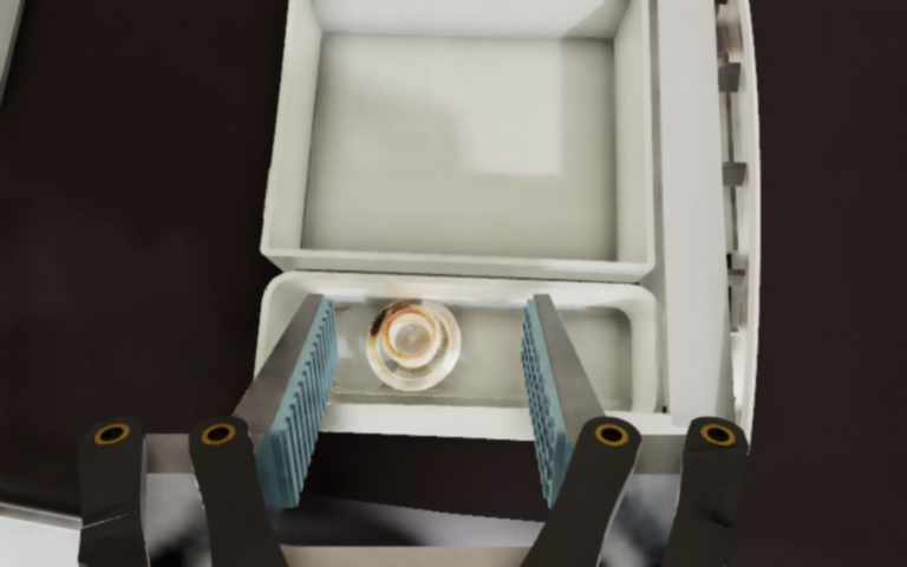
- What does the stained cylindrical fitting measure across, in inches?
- I'd say 1.3 in.
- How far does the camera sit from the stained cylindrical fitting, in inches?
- Close to 7.6 in.
